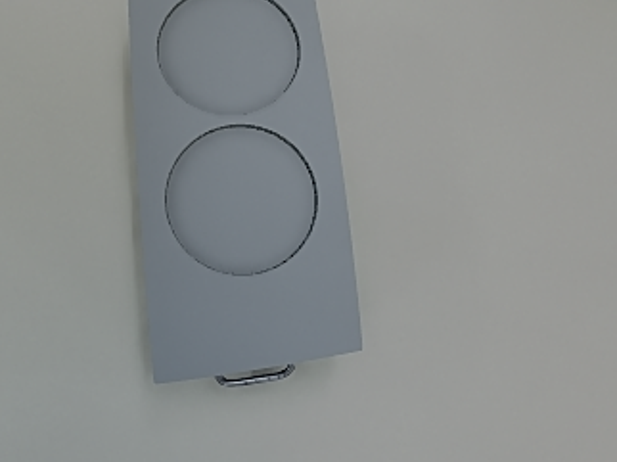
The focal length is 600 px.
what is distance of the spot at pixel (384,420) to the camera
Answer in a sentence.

I'd say 16.2 inches.

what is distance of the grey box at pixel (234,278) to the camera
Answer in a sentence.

I'd say 13.3 inches.

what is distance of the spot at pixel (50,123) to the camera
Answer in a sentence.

I'd say 15.5 inches.

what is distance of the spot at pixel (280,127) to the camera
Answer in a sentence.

I'd say 13.9 inches.

